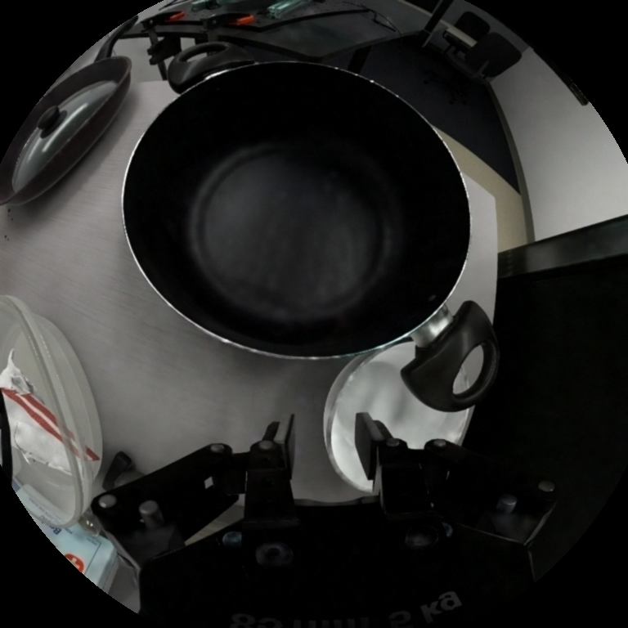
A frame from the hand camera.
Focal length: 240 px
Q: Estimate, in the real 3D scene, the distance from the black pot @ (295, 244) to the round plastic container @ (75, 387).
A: approximately 26.1 centimetres
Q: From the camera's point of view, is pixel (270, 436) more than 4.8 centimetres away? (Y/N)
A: Y
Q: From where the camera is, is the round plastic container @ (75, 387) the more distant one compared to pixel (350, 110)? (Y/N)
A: N
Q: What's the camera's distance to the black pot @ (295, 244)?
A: approximately 22.1 centimetres
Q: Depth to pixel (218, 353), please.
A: approximately 20.4 centimetres
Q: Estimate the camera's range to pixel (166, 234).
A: approximately 17.0 centimetres
